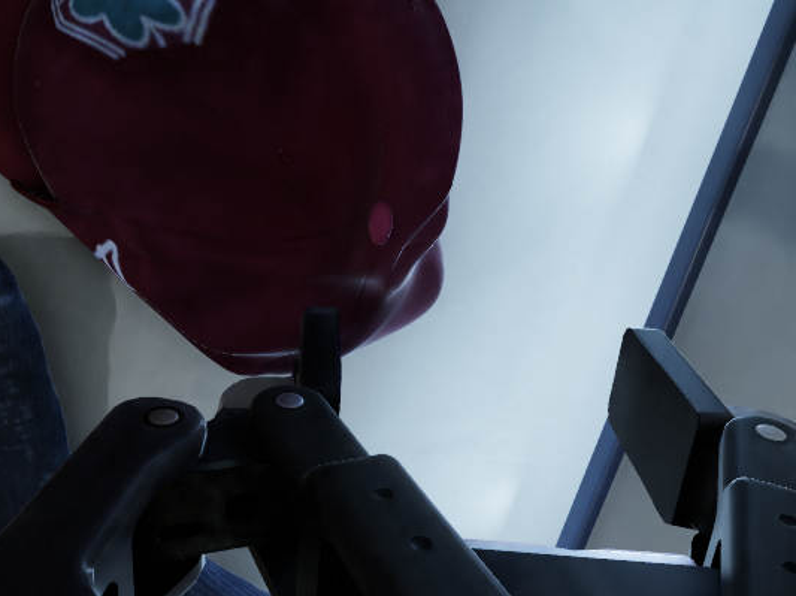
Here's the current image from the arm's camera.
If we only count the gripper's forward direction, how far is the surface at (430, 99) from the fingertips? No need to be exact. -> 11 centimetres
how much sideways and how much vertical for the gripper to target the surface at (430, 99)
No need to be exact. -> left by 0 centimetres, up by 4 centimetres
For alignment with the surface at (605, 191), what lateral step should the arm take? No need to be exact. -> right by 10 centimetres
Measure the sideways offset of the surface at (729, 286) from the jaws. No need to be exact. -> right by 14 centimetres
